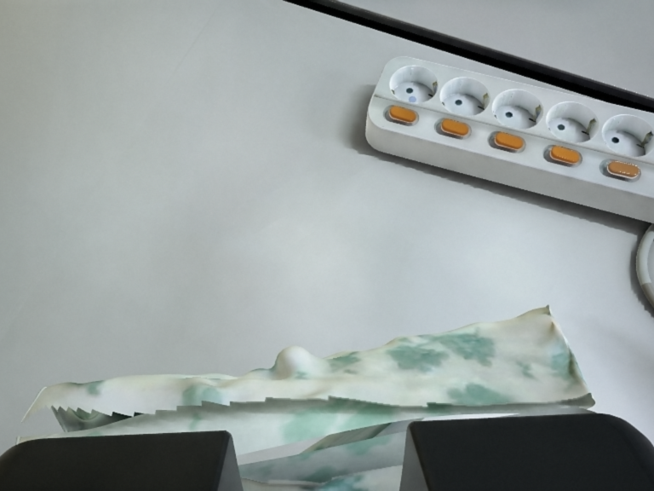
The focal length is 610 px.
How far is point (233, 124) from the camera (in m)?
0.525
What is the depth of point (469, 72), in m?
0.492
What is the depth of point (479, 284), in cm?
45.5
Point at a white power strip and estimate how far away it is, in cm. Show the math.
Location: (530, 145)
Opposite edges: (559, 198), (582, 97)
Span in the image = √((582 − 559)² + (198 − 97)²) = 104 px
True span ≈ 8.1 cm
Depth = focal length × true span / span in the image = 610 × 8.1 / 104 = 47.5 cm
